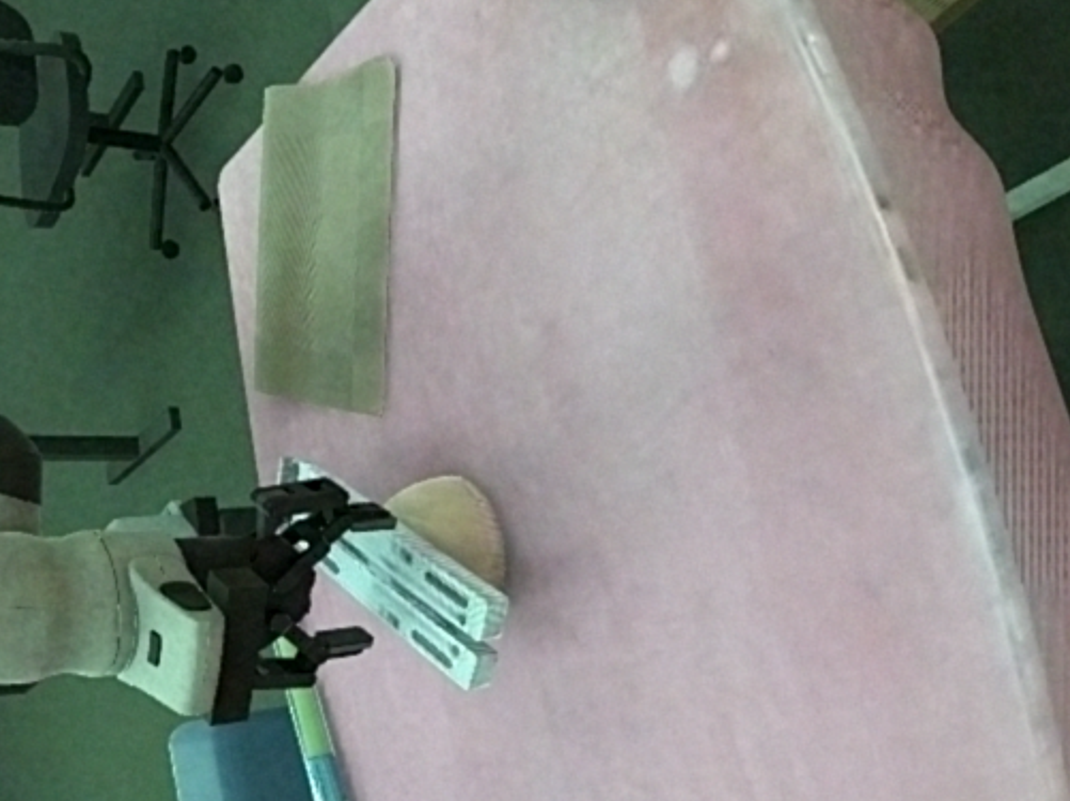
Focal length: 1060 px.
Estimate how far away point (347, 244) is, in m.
0.94
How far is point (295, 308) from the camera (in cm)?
100.2
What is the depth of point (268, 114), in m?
1.05
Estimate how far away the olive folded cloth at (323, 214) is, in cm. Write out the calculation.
Physical size ≈ 30.8 cm
Edge pixels: (317, 407), (329, 77)
Size in the image = √((329 − 317)² + (407 − 77)²) = 330 px
Distance from the camera = focal length × physical size / size in the image = 1060 × 30.8 / 330 = 98.9 cm
